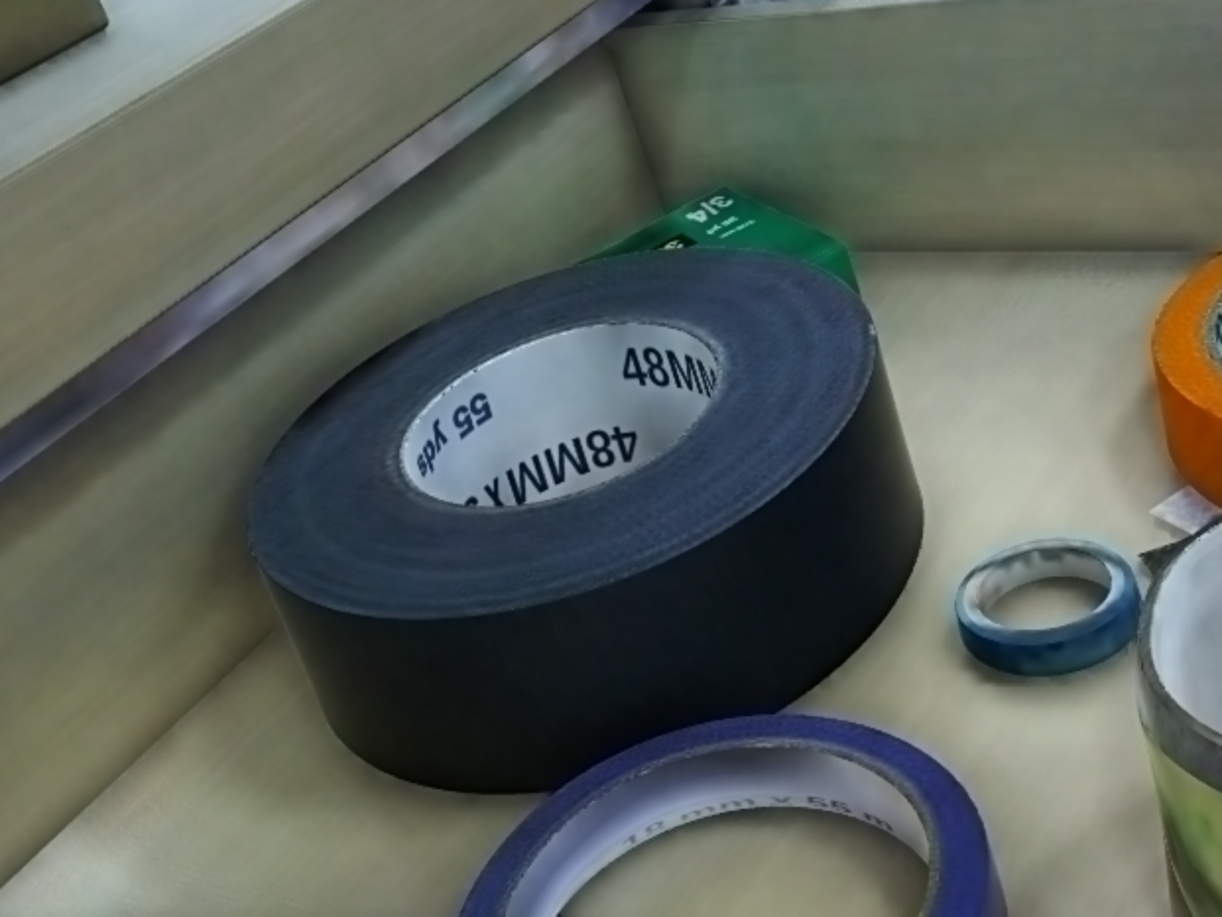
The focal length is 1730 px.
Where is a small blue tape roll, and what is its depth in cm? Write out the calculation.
Location: (1006, 569)
Opposite edges: (958, 625), (1139, 589)
Apparent span = √((1139 − 958)² + (625 − 589)²) = 185 px
Physical span ≈ 3.7 cm
Depth = focal length × physical span / apparent span = 1730 × 3.7 / 185 = 34.6 cm
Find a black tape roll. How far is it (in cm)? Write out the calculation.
Location: (715, 439)
Opposite edges: (285, 625), (897, 408)
Apparent span = √((897 − 285)² + (625 − 408)²) = 649 px
Physical span ≈ 13.9 cm
Depth = focal length × physical span / apparent span = 1730 × 13.9 / 649 = 37.1 cm
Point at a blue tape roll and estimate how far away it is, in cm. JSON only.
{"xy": [733, 746], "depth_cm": 32.9}
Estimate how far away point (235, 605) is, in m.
0.437
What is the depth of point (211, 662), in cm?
43.2
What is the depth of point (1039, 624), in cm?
36.0
